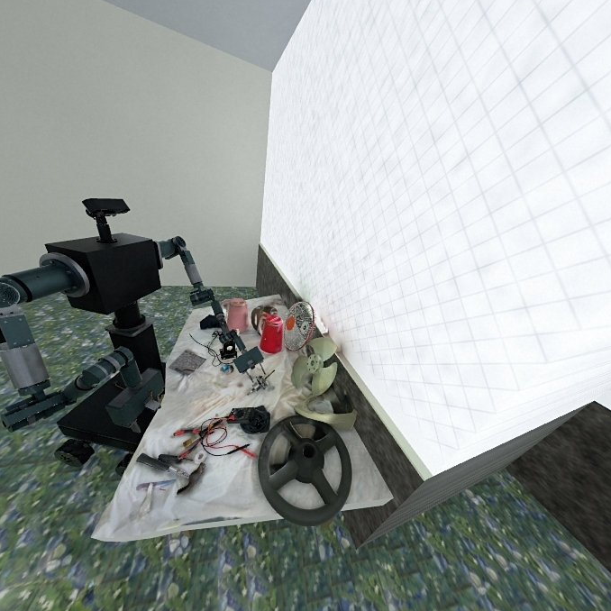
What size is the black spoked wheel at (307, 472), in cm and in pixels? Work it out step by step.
Physical size ≈ 38.9 cm
Opposite edges: (258, 456), (351, 487)
Size in pixels = √((351 − 258)² + (487 − 456)²) = 98 px
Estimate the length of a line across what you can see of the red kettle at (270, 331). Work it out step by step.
Physical size ≈ 27.5 cm
Opposite edges: (270, 314), (270, 353)
Size in pixels = 353 − 314 = 39 px
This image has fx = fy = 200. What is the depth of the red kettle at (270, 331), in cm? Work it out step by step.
Depth = focal length × physical size ÷ size in pixels = 200 × 27.5 ÷ 39 = 141.0 cm
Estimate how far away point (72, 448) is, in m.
1.113
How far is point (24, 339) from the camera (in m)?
0.584
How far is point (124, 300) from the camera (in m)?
0.923
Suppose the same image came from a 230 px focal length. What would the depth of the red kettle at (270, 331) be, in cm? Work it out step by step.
Depth = focal length × physical size ÷ size in pixels = 230 × 27.5 ÷ 39 = 162.2 cm
